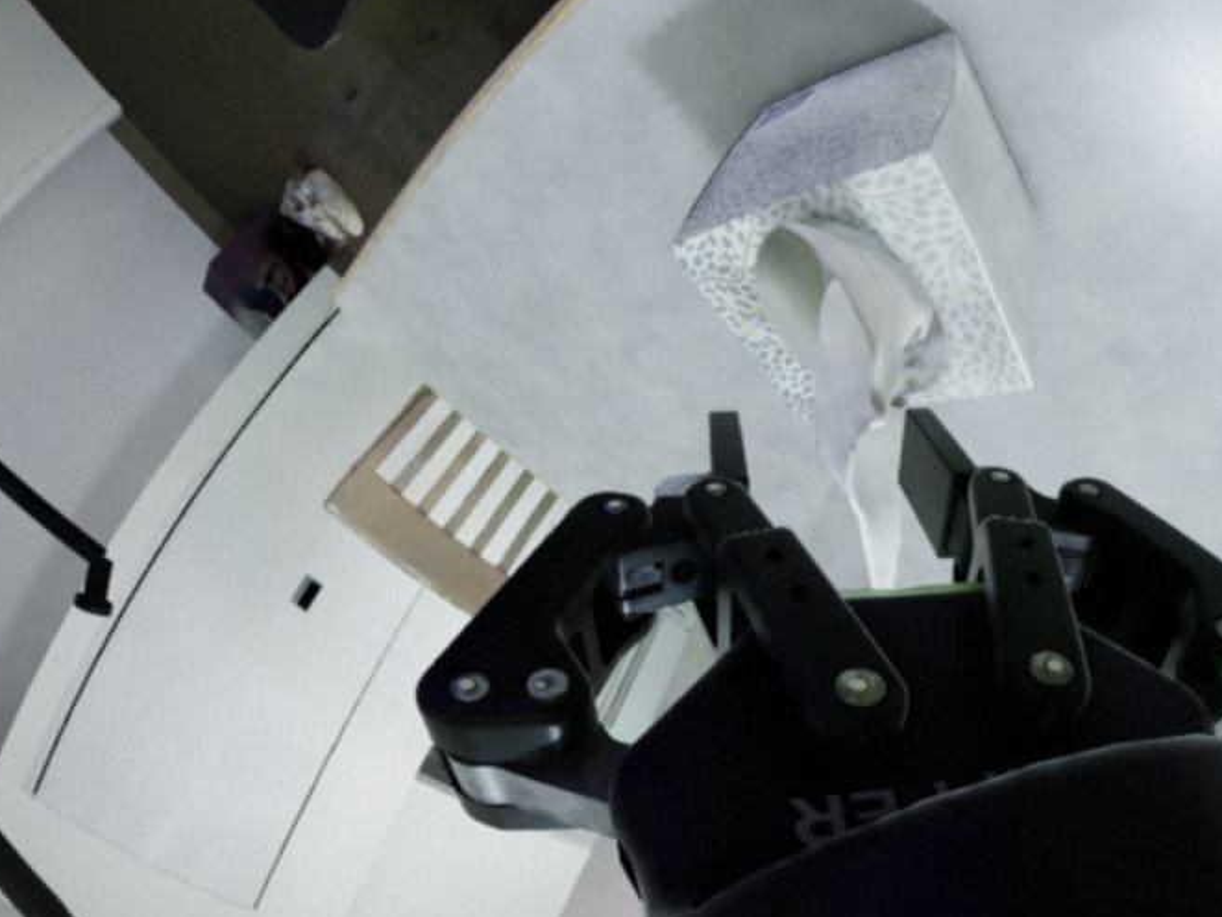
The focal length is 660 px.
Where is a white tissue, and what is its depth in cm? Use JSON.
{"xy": [849, 379], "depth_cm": 16.4}
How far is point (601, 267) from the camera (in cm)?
46.8
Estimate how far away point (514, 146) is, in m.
0.40
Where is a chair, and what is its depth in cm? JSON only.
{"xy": [405, 535], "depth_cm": 104.8}
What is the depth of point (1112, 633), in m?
0.11
